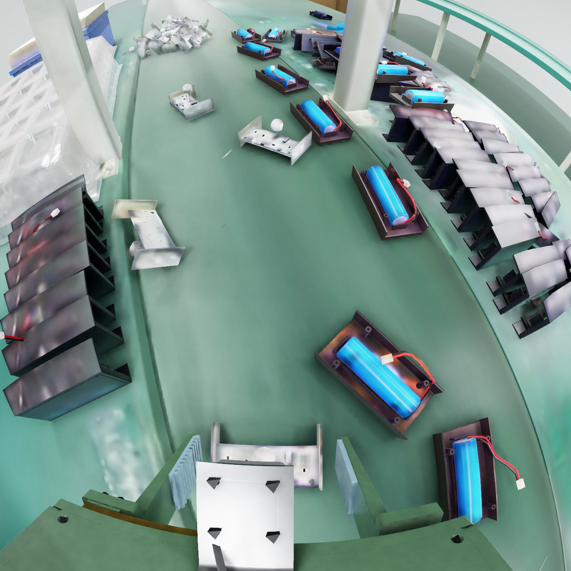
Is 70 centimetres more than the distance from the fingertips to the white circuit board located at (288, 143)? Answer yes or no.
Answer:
Yes.
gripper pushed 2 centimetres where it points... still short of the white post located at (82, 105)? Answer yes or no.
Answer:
Yes.
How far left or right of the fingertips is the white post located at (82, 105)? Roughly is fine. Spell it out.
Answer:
Left by nineteen centimetres.
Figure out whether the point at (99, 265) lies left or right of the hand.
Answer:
Left.
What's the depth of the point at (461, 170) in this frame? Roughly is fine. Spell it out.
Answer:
Twenty-four centimetres.
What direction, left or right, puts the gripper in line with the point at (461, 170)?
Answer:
Right.
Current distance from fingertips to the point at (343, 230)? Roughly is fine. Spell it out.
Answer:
Nineteen centimetres.
